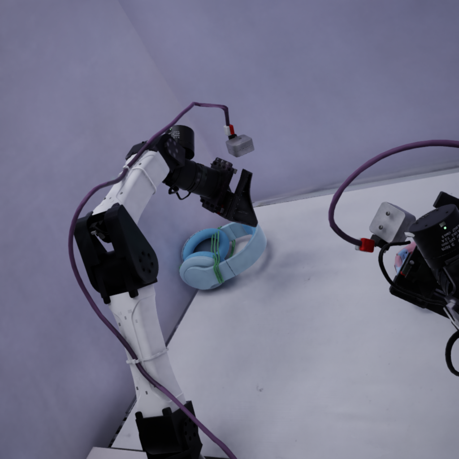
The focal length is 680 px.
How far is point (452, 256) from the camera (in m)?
0.724
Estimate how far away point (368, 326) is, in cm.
119.8
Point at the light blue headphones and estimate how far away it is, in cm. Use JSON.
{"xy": [196, 260], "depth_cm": 148.6}
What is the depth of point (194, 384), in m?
1.305
